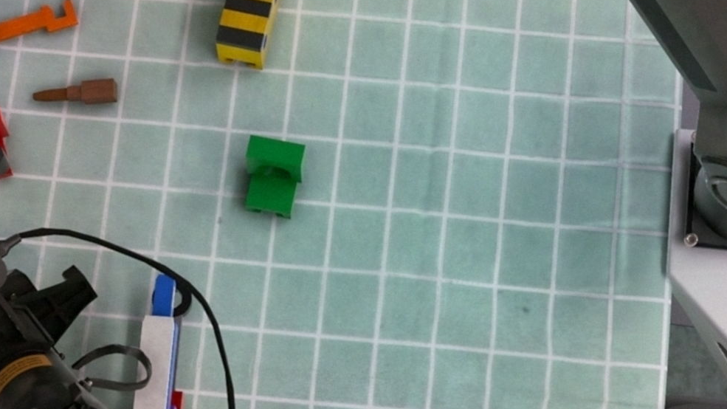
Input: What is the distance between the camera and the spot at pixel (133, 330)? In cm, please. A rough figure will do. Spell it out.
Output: one hundred twenty-six centimetres
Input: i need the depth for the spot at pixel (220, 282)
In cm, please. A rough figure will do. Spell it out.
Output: one hundred twenty-seven centimetres
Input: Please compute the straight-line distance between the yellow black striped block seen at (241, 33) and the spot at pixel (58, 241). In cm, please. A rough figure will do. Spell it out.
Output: nineteen centimetres
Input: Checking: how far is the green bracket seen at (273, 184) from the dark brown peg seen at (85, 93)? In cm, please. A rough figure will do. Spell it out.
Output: fifteen centimetres
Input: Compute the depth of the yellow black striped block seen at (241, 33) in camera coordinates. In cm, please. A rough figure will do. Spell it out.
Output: one hundred twenty-nine centimetres
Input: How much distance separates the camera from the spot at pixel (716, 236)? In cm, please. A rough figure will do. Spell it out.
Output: one hundred twenty-seven centimetres
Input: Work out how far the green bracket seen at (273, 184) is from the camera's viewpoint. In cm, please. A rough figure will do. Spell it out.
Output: one hundred twenty-eight centimetres
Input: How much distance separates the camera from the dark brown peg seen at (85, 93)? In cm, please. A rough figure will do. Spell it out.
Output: one hundred thirty centimetres
